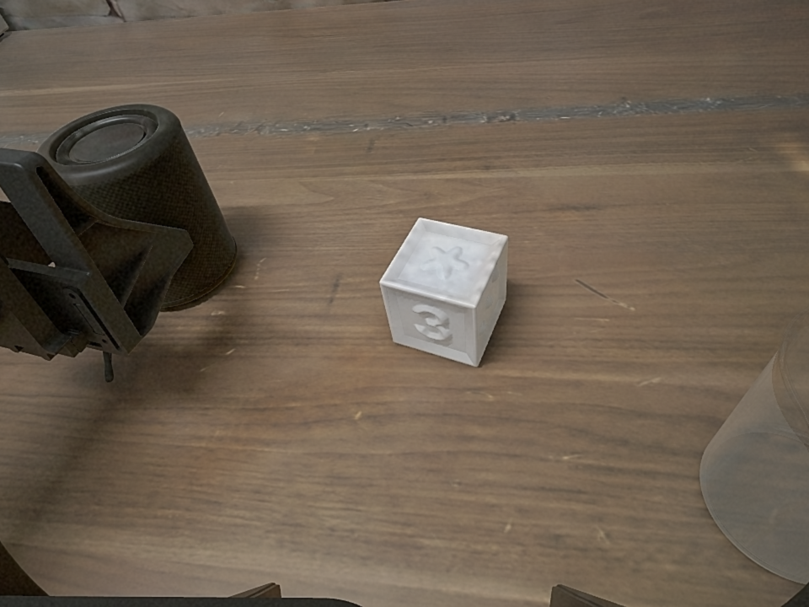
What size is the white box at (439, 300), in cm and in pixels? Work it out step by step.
True size ≈ 7.3 cm
Opposite edges: (424, 351), (462, 226)
Size in pixels = √((462 − 424)² + (351 − 226)²) = 131 px
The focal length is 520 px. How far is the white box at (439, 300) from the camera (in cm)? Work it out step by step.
Depth = focal length × true size ÷ size in pixels = 520 × 7.3 ÷ 131 = 29.0 cm
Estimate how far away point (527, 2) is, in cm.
58.8
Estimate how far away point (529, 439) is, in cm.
25.8
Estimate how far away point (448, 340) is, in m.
0.282
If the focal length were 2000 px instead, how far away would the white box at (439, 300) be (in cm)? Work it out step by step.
Depth = focal length × true size ÷ size in pixels = 2000 × 7.3 ÷ 131 = 111.5 cm
